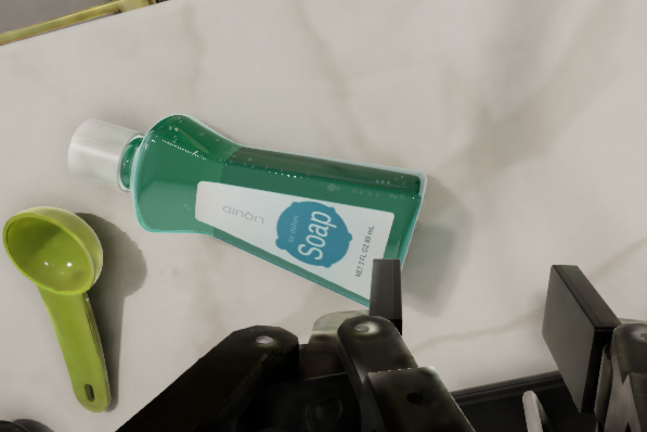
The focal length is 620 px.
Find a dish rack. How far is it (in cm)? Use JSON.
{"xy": [536, 431], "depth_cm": 21.8}
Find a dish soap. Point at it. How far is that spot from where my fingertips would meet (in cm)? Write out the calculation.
Where the fingertips would meet: pixel (469, 299), depth: about 16.8 cm
Dish soap: pixel (346, 215), depth: about 21.3 cm
Forward = object depth - fingertip depth = 21.3 - 16.8 = 4.5 cm
Right of the fingertips: about -3.7 cm
Down from the fingertips: about -2.5 cm
Distance = sqrt(forward^2 + right^2 + down^2) = sqrt(4.5^2 + (-3.7)^2 + (-2.5)^2) = 6.3 cm
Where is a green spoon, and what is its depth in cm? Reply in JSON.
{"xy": [69, 261], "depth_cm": 27.1}
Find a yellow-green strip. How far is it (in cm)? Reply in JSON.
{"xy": [9, 36], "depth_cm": 38.6}
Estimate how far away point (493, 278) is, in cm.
25.1
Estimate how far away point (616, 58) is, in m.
0.211
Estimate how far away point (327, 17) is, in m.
0.218
